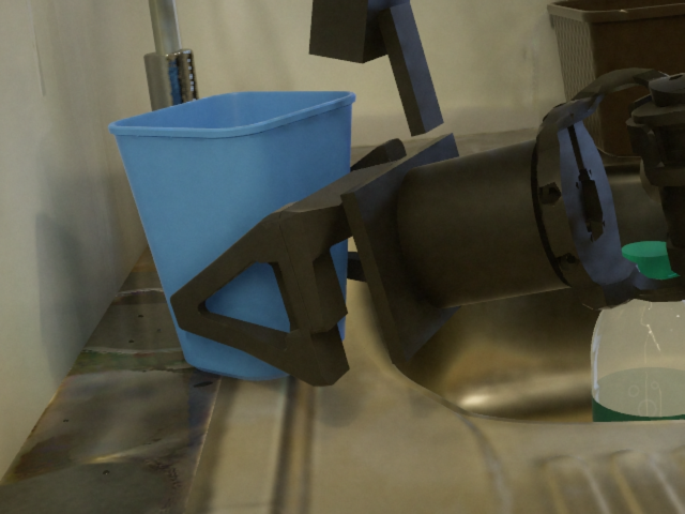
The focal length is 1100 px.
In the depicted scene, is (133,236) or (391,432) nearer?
(391,432)

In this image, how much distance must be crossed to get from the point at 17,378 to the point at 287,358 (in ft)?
0.35

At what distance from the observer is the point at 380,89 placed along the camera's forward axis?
3.081ft

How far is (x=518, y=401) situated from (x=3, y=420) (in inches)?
19.45

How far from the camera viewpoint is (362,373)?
48.2 cm

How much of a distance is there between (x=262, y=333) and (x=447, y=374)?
0.41 metres

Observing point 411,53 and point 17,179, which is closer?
point 411,53

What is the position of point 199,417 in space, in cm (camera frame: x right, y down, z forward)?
(-5.6, 6.3, 43.5)

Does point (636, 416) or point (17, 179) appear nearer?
point (17, 179)

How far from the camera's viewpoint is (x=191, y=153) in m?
0.42

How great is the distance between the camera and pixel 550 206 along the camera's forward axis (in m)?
0.38

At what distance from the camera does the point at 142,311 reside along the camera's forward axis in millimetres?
573

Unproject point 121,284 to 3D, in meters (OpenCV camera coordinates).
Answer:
(-0.124, 0.015, 0.621)

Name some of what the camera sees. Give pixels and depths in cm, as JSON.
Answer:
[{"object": "steel sink tap spout", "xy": [167, 26], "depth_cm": 57.3}]

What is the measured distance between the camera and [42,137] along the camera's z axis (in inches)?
19.49

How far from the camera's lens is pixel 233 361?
45.5cm

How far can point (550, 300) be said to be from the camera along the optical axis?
2.710 feet

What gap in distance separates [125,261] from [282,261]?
0.26 meters
